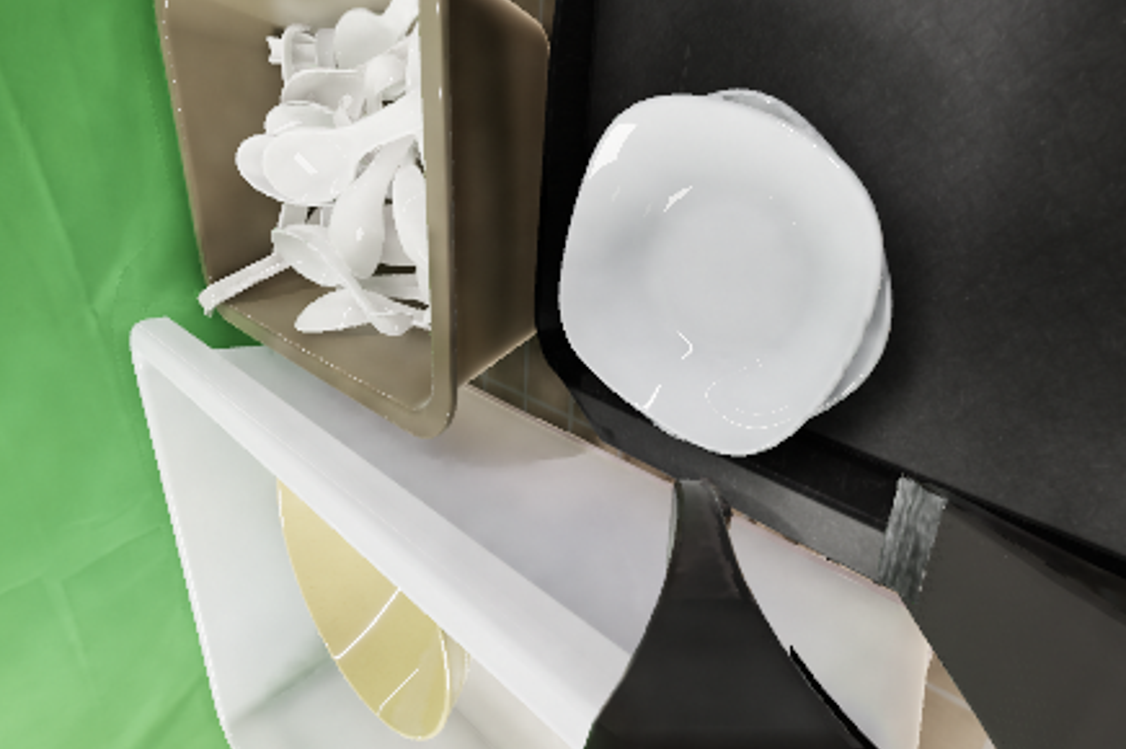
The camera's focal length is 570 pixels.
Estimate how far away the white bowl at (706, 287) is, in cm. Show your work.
True span: about 12.5 cm
Edges: (645, 413), (789, 124)
Span in the image = sqrt((789 - 645)^2 + (413 - 124)^2) = 323 px
Depth = focal length * true span / span in the image = 570 * 12.5 / 323 = 22.1 cm
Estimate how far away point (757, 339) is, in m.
0.23
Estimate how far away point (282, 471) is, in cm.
24.5
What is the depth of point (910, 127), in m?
0.19
